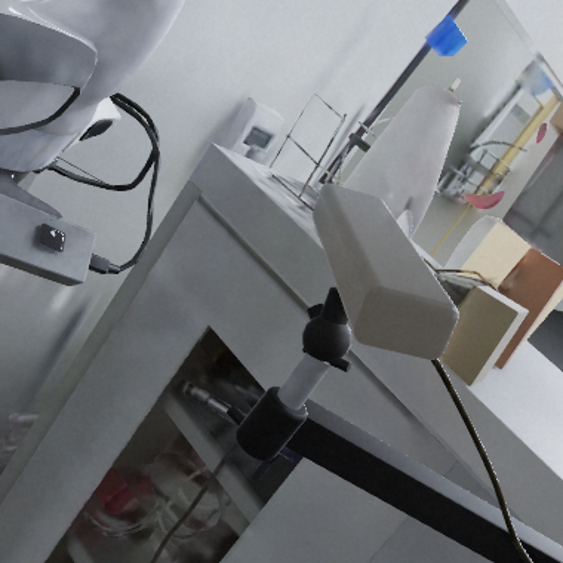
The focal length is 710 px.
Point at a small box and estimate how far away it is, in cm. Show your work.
Pixel: (483, 313)
Endpoints: (453, 370), (502, 295)
Apparent size = √((502 − 453)² + (370 − 295)²) = 90 px
Real size ≈ 8.8 cm
Depth = focal length × real size / apparent size = 710 × 8.8 / 90 = 69.4 cm
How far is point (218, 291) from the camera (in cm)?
80.2
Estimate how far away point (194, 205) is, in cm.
83.0
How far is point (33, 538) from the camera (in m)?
0.933
